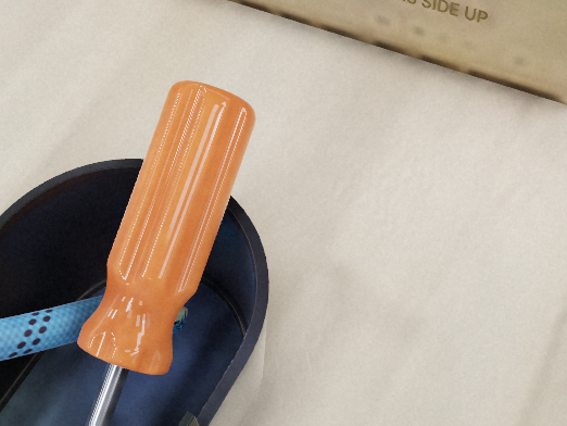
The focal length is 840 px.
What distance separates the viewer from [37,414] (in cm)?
28.8

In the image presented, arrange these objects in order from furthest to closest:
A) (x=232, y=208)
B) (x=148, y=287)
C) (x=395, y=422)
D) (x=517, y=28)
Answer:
(x=517, y=28) → (x=395, y=422) → (x=232, y=208) → (x=148, y=287)

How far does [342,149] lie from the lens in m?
0.343

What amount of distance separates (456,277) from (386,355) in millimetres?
40

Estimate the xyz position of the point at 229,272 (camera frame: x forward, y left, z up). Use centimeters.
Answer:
(29.3, 1.9, -2.1)

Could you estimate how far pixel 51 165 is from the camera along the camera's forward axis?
0.349 metres

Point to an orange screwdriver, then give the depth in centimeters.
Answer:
[181,171], 23.9 centimeters

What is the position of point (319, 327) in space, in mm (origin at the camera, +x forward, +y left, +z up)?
(303, -13, -41)

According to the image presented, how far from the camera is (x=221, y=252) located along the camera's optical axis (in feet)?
0.949

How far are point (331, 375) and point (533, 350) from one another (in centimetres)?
6.9

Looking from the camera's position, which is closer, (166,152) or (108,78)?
(166,152)

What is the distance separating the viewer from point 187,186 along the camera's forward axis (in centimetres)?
23.9

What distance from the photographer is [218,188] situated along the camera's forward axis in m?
0.245

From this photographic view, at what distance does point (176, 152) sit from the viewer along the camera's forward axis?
0.242 meters

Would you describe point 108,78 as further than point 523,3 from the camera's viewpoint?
Yes

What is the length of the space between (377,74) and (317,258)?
0.093 meters

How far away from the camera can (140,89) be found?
14.49 inches

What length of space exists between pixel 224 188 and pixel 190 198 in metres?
0.012
